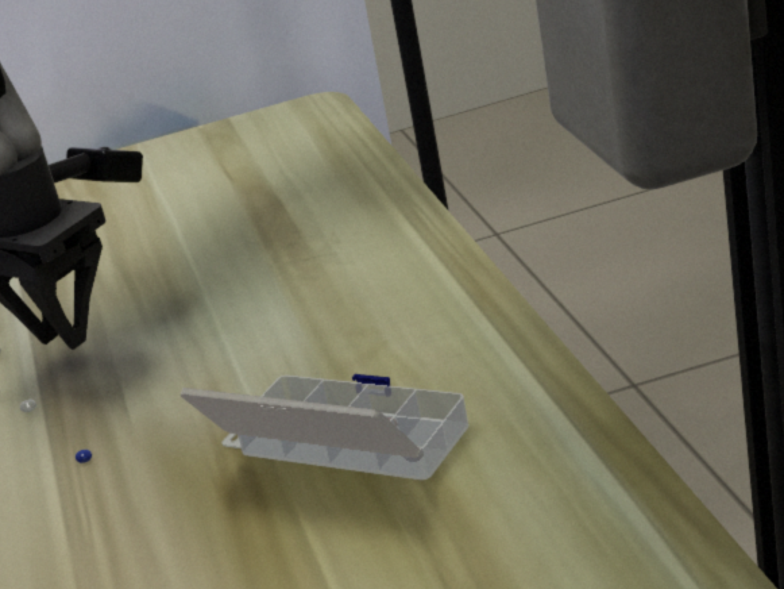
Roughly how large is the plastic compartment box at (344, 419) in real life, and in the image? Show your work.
Real size ≈ 17.2 cm
Edges: (182, 397), (461, 436)
Size in pixels = sqrt((461 - 182)^2 + (436 - 397)^2) = 282 px
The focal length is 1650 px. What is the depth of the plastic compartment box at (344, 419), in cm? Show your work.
Distance = focal length * real size / size in pixels = 1650 * 17.2 / 282 = 100.6 cm
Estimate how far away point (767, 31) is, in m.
1.10
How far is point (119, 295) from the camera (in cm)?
131.1
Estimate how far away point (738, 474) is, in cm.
215.3
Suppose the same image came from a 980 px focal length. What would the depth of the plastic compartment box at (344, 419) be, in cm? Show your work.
Distance = focal length * real size / size in pixels = 980 * 17.2 / 282 = 59.8 cm
